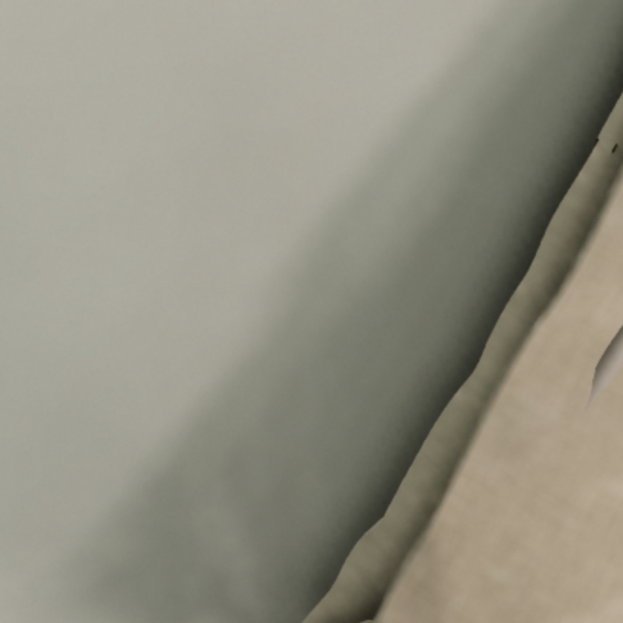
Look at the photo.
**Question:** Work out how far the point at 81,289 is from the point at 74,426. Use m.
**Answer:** 0.023m

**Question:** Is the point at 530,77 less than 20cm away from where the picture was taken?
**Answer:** yes

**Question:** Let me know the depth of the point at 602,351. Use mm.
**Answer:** 130mm

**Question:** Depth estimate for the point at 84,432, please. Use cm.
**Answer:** 16.0cm

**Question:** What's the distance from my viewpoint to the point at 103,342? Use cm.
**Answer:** 15.7cm

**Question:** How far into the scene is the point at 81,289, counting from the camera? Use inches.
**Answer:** 6.1in

